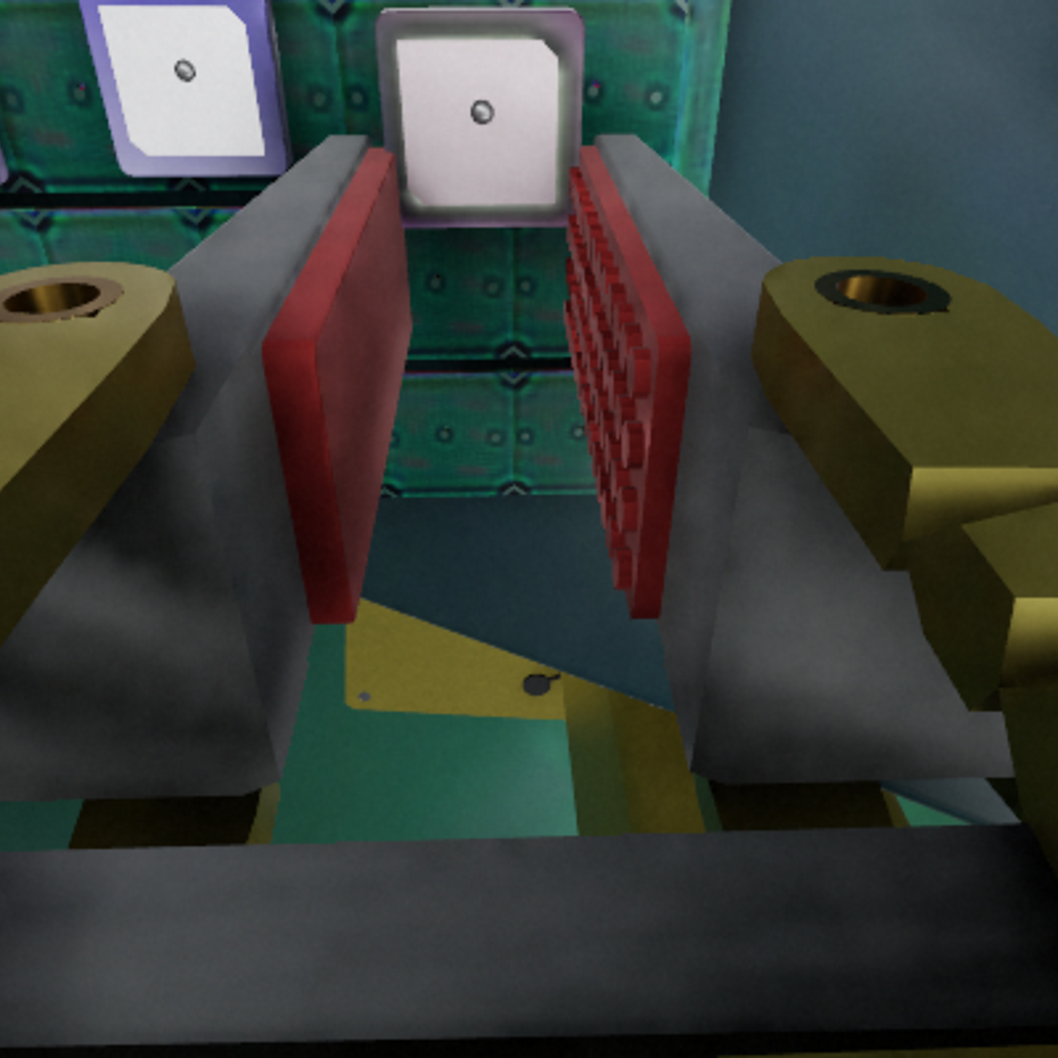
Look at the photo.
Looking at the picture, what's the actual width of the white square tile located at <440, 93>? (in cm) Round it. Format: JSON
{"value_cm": 2}
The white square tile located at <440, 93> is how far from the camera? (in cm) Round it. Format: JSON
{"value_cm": 9}
